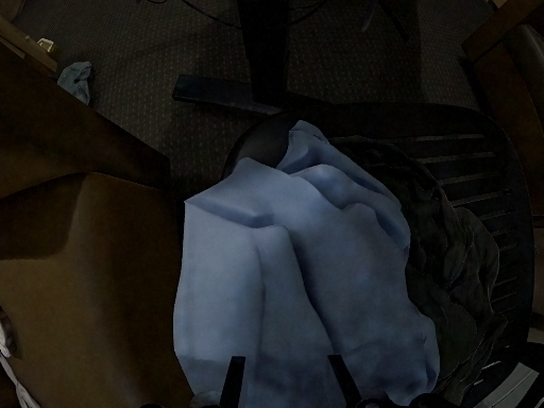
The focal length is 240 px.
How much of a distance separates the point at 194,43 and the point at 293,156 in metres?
0.86

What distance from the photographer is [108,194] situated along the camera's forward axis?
297 mm

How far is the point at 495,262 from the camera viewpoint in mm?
196

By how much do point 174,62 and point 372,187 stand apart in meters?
0.87

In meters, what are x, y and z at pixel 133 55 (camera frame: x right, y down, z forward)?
(-0.570, -0.610, 0.725)

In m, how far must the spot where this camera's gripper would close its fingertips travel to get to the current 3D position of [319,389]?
0.04

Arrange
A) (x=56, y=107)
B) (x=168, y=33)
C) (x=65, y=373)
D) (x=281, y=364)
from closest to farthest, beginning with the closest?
(x=281, y=364), (x=56, y=107), (x=65, y=373), (x=168, y=33)

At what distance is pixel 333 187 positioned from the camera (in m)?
0.15

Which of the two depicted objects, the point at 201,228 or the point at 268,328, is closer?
the point at 268,328

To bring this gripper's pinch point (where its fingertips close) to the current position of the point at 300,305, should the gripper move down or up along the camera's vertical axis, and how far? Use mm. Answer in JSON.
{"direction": "up", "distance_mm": 30}

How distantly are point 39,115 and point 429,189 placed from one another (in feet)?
1.41

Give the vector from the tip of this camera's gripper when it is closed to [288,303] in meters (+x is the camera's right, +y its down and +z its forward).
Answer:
(0.001, -0.032, 0.016)

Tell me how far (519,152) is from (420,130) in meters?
0.83

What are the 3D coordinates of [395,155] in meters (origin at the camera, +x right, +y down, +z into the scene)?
(0.118, -0.046, 0.202)

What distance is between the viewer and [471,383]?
18.9 centimetres

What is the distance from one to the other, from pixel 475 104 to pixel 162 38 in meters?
1.35

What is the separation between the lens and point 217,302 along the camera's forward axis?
0.12 meters

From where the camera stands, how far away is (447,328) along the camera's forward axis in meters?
0.18

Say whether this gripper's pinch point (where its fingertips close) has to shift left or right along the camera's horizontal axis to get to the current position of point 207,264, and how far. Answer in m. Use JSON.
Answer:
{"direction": "left", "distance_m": 0.042}

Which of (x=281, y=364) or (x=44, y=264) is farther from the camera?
(x=44, y=264)

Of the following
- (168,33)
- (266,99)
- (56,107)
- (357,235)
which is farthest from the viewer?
(168,33)

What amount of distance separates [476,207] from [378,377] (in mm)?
221

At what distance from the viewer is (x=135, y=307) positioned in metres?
0.32

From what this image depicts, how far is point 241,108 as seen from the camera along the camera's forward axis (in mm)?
607

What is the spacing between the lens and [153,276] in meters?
0.40

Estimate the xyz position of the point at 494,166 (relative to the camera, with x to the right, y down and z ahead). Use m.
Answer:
(0.284, -0.048, 0.205)
